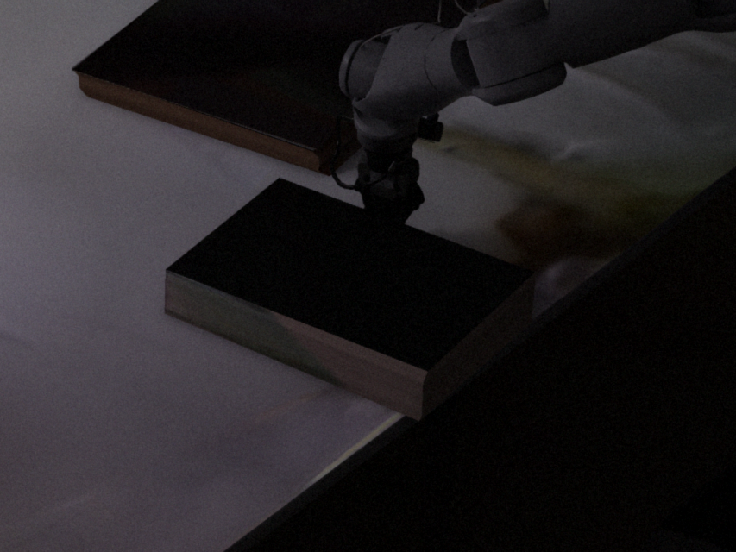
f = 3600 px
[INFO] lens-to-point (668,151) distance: 4.82 m.
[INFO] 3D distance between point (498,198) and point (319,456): 0.61 m.
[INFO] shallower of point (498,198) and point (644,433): Point (498,198).
